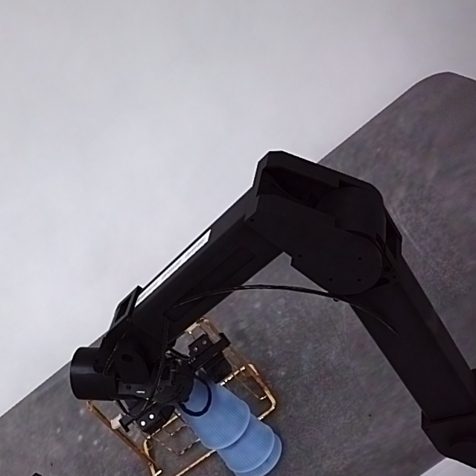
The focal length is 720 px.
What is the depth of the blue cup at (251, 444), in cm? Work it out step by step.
Physical size ≈ 8.3 cm
Edges: (229, 468), (268, 426)
Size in pixels = √((268 − 229)² + (468 − 426)²) = 57 px
Depth = focal length × physical size / size in pixels = 720 × 8.3 / 57 = 104.8 cm
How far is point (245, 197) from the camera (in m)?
0.617
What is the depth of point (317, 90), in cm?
142.8
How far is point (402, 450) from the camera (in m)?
0.907
